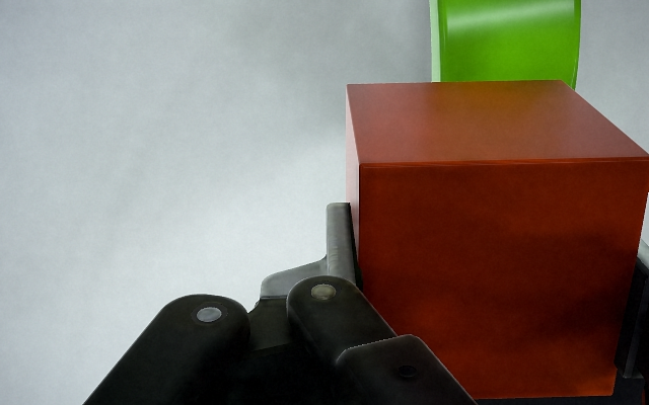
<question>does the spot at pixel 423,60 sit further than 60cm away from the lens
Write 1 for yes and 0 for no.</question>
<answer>0</answer>
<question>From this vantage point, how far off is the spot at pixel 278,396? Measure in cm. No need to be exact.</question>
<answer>The spot at pixel 278,396 sits about 12cm away.</answer>
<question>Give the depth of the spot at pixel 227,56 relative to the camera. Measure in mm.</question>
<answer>The depth is 287mm.</answer>
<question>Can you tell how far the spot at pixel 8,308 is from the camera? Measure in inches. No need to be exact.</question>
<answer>The camera is 13in from the spot at pixel 8,308.</answer>
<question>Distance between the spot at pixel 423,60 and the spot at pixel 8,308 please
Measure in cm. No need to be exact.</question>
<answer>Roughly 21cm.</answer>
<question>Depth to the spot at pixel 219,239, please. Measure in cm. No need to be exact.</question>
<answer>Estimated at 32cm.</answer>
